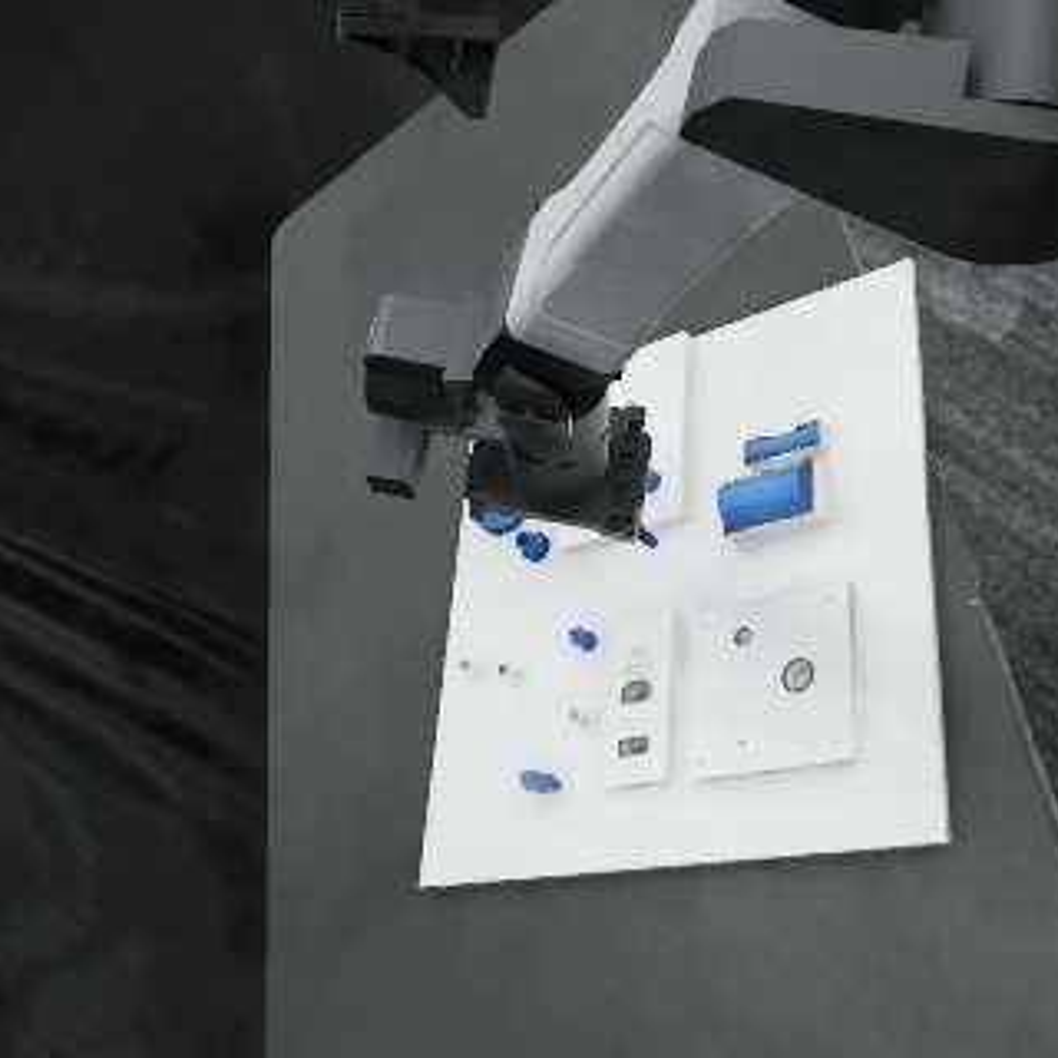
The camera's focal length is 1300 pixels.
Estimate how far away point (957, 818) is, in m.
0.690
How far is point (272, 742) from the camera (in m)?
1.093
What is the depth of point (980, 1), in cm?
36.7
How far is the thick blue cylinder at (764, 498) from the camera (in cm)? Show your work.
Physical size ≈ 6.1 cm
Edge pixels: (717, 512), (809, 485)
Size in the image = √((809 − 717)² + (512 − 485)²) = 96 px
Depth = focal length × physical size ÷ size in the image = 1300 × 6.1 ÷ 96 = 82.6 cm
